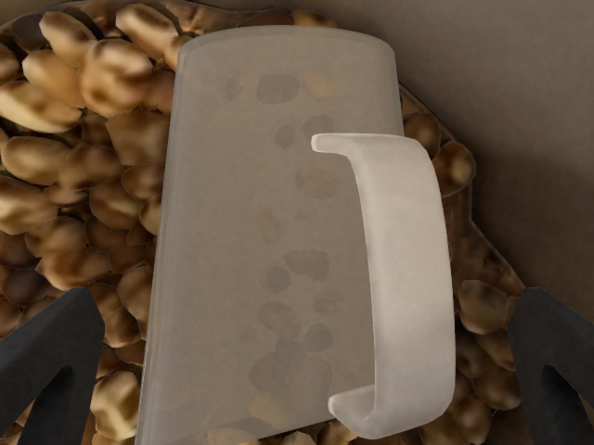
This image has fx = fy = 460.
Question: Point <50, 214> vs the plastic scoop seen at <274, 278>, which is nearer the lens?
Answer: The plastic scoop seen at <274, 278>

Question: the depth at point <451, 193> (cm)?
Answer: 13.3 centimeters

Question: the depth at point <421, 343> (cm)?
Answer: 6.9 centimeters

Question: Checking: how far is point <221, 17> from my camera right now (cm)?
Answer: 13.2 centimeters

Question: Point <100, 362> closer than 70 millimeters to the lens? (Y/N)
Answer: N

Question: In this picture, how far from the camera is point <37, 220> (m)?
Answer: 0.138 meters

